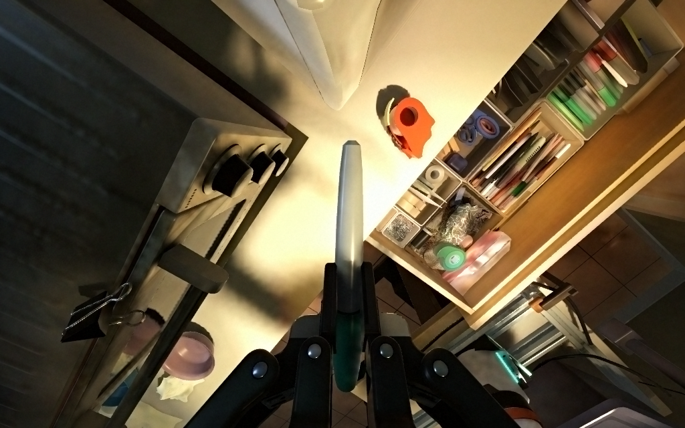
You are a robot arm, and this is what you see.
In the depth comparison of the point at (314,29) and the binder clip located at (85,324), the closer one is the point at (314,29).
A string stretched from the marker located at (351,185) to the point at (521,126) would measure 61.0 cm.
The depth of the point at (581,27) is 43.8 cm.
